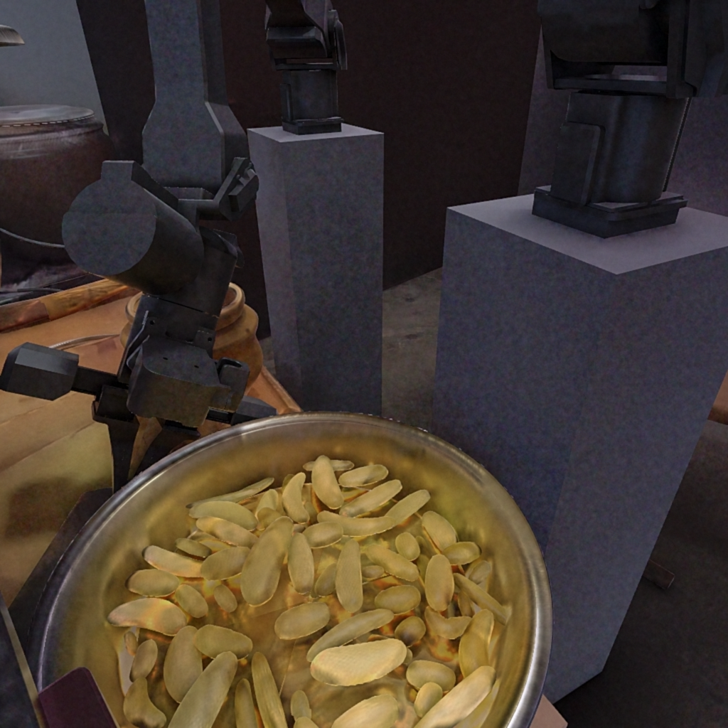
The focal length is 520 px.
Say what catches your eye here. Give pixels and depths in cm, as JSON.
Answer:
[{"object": "potato wedge", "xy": [353, 599], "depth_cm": 26.1}]

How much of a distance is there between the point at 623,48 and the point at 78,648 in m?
0.40

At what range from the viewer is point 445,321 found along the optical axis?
0.39 m

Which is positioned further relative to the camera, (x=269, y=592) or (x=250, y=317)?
(x=250, y=317)

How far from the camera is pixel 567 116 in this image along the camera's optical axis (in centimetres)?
29.5

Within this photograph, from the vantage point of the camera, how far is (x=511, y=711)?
211mm

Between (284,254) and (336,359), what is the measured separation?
0.599 feet

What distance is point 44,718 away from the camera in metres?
0.09

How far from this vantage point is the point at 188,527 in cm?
34.9

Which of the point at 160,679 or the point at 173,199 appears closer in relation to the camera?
the point at 160,679

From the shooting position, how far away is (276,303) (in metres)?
0.81

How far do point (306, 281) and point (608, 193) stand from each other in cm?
47.4

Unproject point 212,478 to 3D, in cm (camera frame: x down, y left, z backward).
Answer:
(8.0, 10.5, -35.9)

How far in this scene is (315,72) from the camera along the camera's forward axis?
0.63 m

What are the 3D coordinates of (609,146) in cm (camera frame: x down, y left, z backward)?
(-11.7, -13.2, -27.8)

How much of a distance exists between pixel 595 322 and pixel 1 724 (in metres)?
0.27

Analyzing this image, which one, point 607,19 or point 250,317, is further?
point 250,317

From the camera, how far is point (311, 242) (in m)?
0.69
